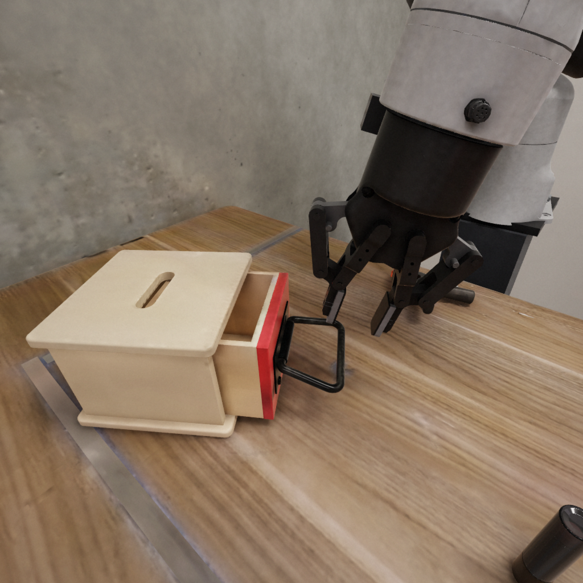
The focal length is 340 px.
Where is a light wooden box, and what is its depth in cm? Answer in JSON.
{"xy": [187, 336], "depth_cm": 26.1}
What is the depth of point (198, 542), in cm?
24.6
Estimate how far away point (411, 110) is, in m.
0.188
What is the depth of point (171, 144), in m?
0.662
